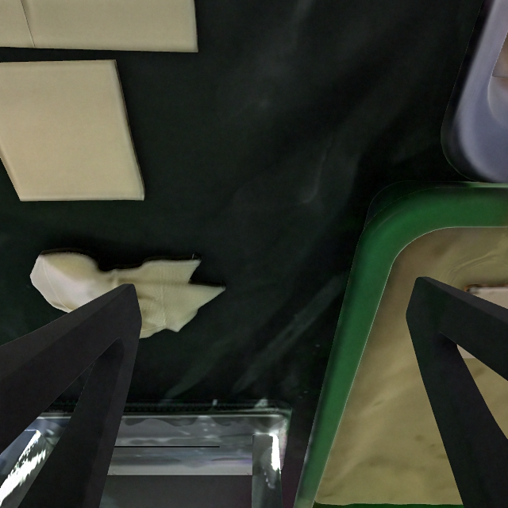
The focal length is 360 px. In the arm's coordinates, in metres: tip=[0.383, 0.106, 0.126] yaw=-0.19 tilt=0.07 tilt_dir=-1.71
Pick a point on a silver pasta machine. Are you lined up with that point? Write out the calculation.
Silver pasta machine: pixel (211, 422)
Going straight down, the gripper lands at: (266, 191)
Offset right in the image ≈ -0.034 m
Offset up in the image ≈ -0.169 m
Image right, in the arm's axes = (cos(yaw), sin(yaw)) = (cos(-0.19), sin(-0.19)) = (0.982, -0.189)
Image up, in the arm's axes = (-sin(yaw), cos(yaw)) = (0.189, 0.982)
Move = offset right × image right + offset up × image up = -0.034 × (0.982, -0.189) + (-0.169) × (0.189, 0.982) = (-0.065, -0.160) m
New position = tip + move = (0.383, 0.106) + (-0.065, -0.160) = (0.318, -0.054) m
Length of the move = √((-0.065)² + (-0.160)²) = 0.173 m
Lined up (within 0.02 m)? 0.173 ≥ 0.02, so no
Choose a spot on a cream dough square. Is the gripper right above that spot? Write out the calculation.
Cream dough square: pixel (68, 108)
Going straight down, the gripper lands at: (266, 191)
Offset right in the image ≈ -0.071 m
Offset up in the image ≈ 0.033 m
Image right, in the arm's axes = (cos(yaw), sin(yaw)) = (cos(-0.19), sin(-0.19)) = (0.982, -0.189)
Image up, in the arm's axes = (-sin(yaw), cos(yaw)) = (0.189, 0.982)
Move = offset right × image right + offset up × image up = -0.071 × (0.982, -0.189) + 0.033 × (0.189, 0.982) = (-0.063, 0.046) m
New position = tip + move = (0.383, 0.106) + (-0.063, 0.046) = (0.320, 0.152) m
Length of the move = √((-0.063)² + 0.046²) = 0.078 m
Lined up (within 0.02 m)? 0.078 ≥ 0.02, so no
